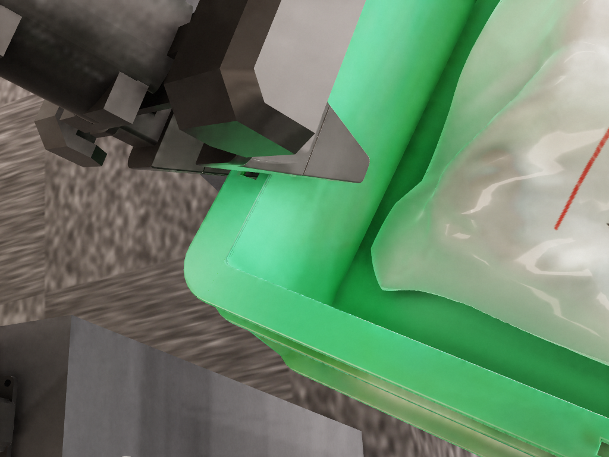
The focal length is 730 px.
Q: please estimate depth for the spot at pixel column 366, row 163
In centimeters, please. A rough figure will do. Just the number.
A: 29
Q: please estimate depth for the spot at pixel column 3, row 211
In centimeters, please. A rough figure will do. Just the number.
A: 161
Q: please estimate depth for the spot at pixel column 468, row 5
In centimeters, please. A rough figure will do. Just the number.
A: 39
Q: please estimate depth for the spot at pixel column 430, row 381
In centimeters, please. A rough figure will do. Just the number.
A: 22
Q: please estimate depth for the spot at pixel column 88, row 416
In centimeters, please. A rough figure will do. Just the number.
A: 50
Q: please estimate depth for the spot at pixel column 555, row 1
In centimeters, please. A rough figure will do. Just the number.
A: 29
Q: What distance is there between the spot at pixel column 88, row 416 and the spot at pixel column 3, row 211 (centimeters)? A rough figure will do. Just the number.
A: 124
